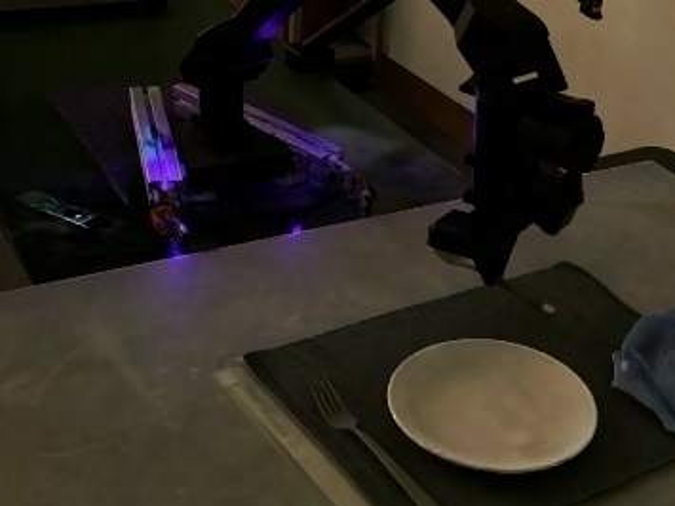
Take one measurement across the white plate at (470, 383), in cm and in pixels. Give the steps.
Actual size: about 19.7 cm
Edges: (387, 406), (596, 406)
Size in the image = 596 - 387 = 209 px
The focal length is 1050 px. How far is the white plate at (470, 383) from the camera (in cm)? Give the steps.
Depth = focal length * actual size / size in the image = 1050 * 19.7 / 209 = 99.0 cm
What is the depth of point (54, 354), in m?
1.004
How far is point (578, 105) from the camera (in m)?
0.951
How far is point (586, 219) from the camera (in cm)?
136.1
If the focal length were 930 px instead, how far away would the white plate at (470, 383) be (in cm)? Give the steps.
Depth = focal length * actual size / size in the image = 930 * 19.7 / 209 = 87.7 cm
